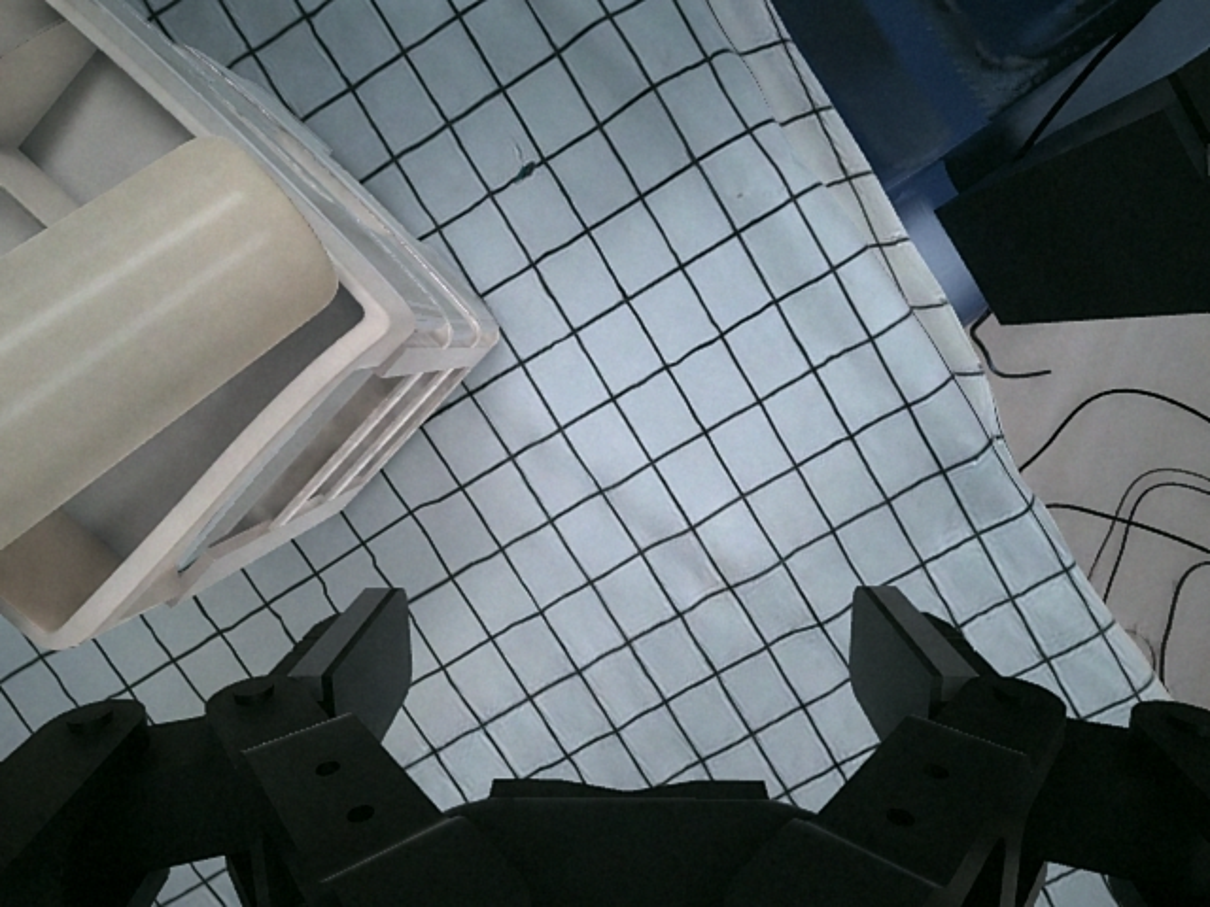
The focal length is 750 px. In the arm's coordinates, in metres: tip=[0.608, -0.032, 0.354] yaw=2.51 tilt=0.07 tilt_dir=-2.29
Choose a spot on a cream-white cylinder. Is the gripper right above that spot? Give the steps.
Cream-white cylinder: at (72, 407)
Where the gripper would land: (624, 435)
Error right in the picture ~ -0.150 m
Error up in the picture ~ 0.041 m
Picture right, in the arm's axes = (cos(yaw), sin(yaw)) = (cos(2.51), sin(2.51)) = (-0.807, 0.590)
Picture up, in the arm's axes = (-sin(yaw), cos(yaw)) = (-0.590, -0.807)
Move = error right * picture right + error up * picture up = -0.150 * (-0.807, 0.590) + 0.041 * (-0.590, -0.807) = (0.097, -0.122) m
Target = tip + move = (0.608, -0.032) + (0.097, -0.122) = (0.705, -0.154) m
Distance to move = sqrt(0.097**2 + (-0.122)**2) = 0.156 m
Lined up (within 0.02 m)? 0.156 >= 0.02, so no
